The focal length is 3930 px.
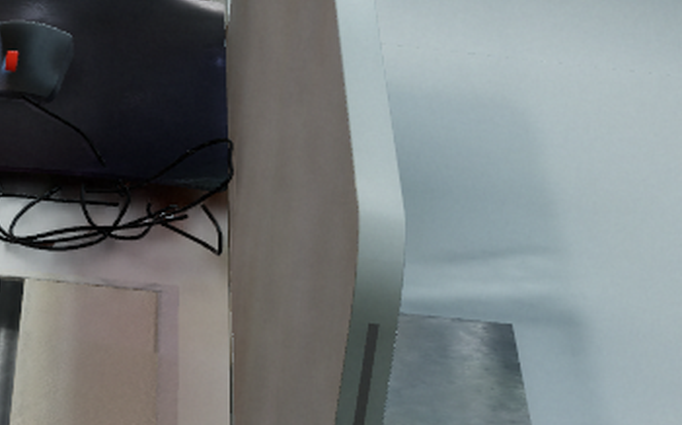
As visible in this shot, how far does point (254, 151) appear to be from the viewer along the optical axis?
2189 mm

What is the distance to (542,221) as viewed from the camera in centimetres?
249.0

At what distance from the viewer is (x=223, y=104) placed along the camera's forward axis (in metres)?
2.55

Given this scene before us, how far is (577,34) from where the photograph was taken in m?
2.87

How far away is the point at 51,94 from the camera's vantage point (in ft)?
8.24

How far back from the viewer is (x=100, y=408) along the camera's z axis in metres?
2.13

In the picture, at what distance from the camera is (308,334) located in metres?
1.64

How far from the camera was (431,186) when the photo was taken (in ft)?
8.29

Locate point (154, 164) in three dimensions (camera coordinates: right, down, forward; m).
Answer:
(-0.115, -0.030, 2.434)

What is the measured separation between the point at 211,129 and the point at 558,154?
254 millimetres

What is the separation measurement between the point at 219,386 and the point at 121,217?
0.22 m

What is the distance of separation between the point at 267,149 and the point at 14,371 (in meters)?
0.21

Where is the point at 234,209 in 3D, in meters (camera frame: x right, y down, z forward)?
(-0.063, -0.002, 2.319)

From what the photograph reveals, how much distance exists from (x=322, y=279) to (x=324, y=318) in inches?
1.42
